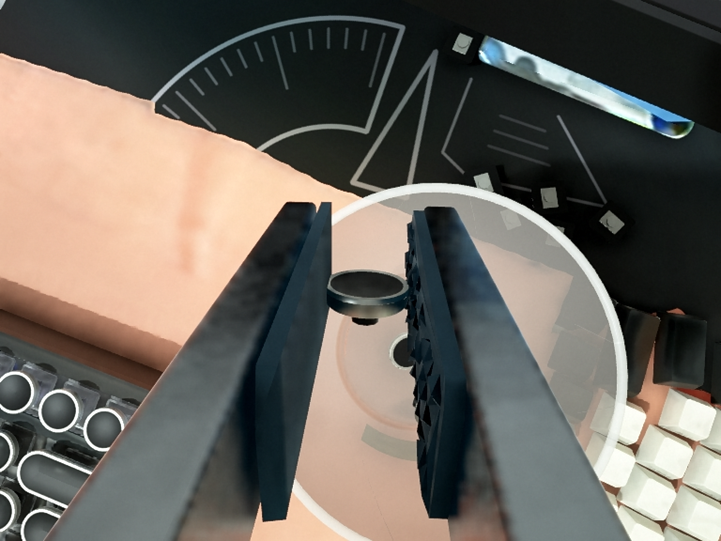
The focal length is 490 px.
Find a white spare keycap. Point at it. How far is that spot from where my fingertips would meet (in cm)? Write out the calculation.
Where the fingertips would meet: at (368, 252), depth ≈ 9.6 cm
White spare keycap: at (648, 487), depth ≈ 19.8 cm
Forward = object depth - fingertip depth = 19.8 - 9.6 = 10.2 cm
Right of the fingertips ≈ 11.5 cm
Down from the fingertips ≈ 9.2 cm
Total distance = √(forward² + right² + down²) = √(10.2² + 11.5² + 9.2²) = 17.9 cm
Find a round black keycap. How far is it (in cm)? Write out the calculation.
Pixel: (21, 383)
Edges: (19, 370), (19, 413)
Span in pixels = 413 - 370 = 43 px
True span ≈ 1.6 cm
Distance = focal length · true span / span in pixels = 490 · 1.6 / 43 = 18.2 cm
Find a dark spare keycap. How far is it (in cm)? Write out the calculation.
Pixel: (670, 339)
Edges: (677, 387), (682, 313)
Span in pixels = √((682 - 677)² + (387 - 313)²) = 74 px
True span ≈ 3.2 cm
Distance = focal length · true span / span in pixels = 490 · 3.2 / 74 = 21.2 cm
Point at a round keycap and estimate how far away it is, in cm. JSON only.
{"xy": [370, 299], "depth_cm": 8.5}
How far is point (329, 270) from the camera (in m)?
0.093
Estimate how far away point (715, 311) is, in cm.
21.6
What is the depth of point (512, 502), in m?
0.032
